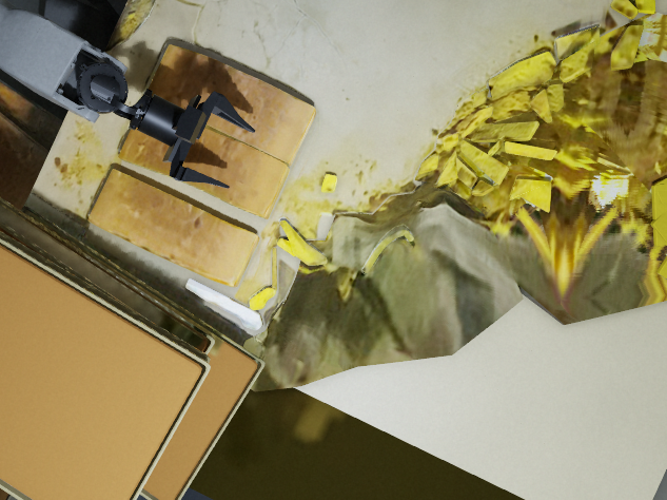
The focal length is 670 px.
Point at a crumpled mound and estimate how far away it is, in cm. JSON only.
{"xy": [409, 255], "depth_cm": 101.6}
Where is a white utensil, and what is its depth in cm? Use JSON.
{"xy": [194, 286], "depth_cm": 111.7}
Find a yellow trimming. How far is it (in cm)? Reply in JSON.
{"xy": [300, 247], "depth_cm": 108.7}
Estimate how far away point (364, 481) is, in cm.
107.9
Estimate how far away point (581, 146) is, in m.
1.01
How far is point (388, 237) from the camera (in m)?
1.03
